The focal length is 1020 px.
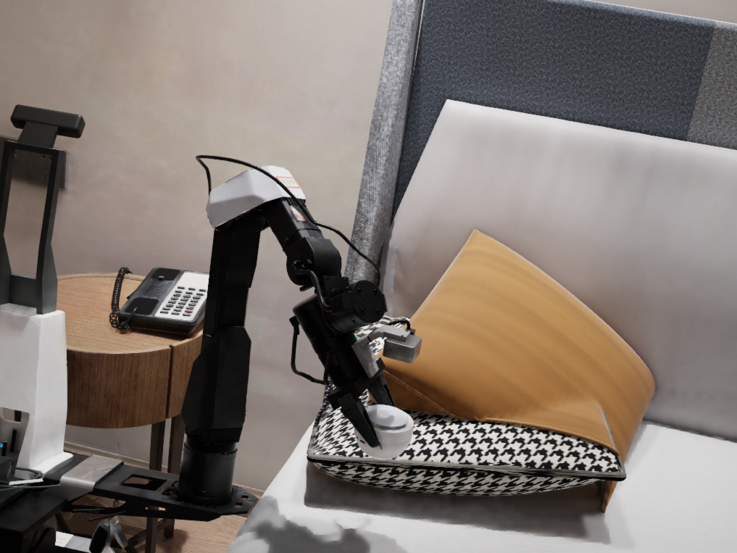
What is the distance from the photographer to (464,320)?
1.638m

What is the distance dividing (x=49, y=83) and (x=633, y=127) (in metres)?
1.233

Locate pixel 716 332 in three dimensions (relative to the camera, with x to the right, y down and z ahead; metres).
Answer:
(0.625, 0.100, 1.835)

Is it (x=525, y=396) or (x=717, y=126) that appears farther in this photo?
(x=717, y=126)

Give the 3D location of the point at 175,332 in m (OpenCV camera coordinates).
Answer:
(-0.365, 0.106, 1.932)

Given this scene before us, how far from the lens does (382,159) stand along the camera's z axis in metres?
1.890

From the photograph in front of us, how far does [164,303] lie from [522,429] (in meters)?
0.782

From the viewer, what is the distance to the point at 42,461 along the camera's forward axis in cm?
156.8

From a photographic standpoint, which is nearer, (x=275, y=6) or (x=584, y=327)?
(x=584, y=327)

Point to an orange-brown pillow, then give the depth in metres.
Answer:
(488, 341), 1.619 metres

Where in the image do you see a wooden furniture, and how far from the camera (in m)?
(106, 377), 1.839 m

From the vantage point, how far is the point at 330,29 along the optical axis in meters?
2.048

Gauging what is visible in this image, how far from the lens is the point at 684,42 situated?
5.959 ft

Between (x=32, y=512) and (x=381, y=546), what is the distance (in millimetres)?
492

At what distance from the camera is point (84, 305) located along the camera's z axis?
79.68 inches

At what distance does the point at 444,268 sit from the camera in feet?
6.282

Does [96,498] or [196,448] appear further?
[96,498]

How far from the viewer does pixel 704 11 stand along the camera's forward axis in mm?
1886

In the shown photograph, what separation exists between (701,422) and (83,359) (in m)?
1.132
